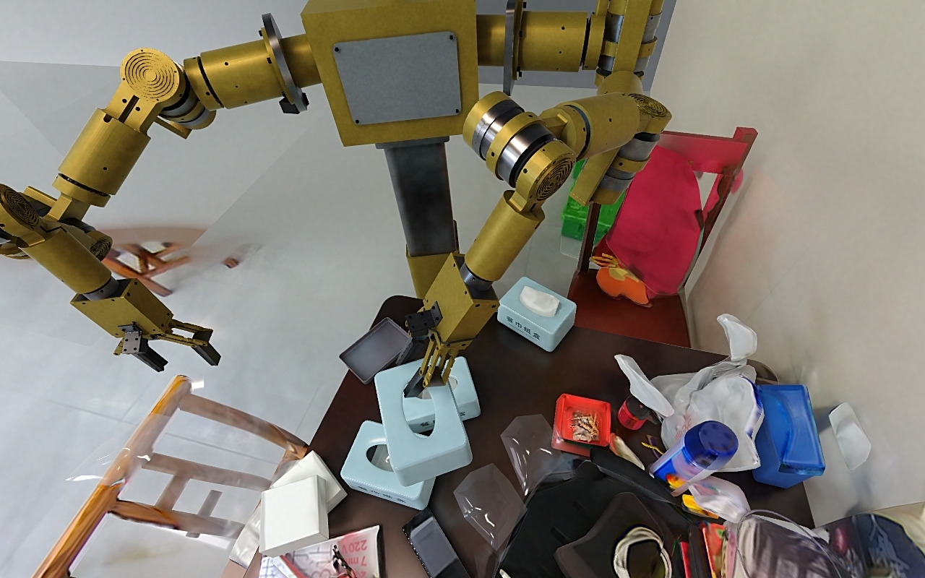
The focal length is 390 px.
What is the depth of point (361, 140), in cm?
86.1
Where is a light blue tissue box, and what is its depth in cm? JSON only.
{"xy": [454, 451], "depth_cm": 52.6}
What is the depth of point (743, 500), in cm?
59.7
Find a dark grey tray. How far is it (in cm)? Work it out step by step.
Pixel: (372, 351)
Edges: (351, 371), (400, 327)
Size in the image = sqrt((400 - 351)**2 + (371 - 327)**2) = 66 px
True size ~ 15.6 cm
Depth = focal length * true size / size in the image = 390 * 15.6 / 66 = 92.2 cm
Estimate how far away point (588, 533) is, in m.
0.649
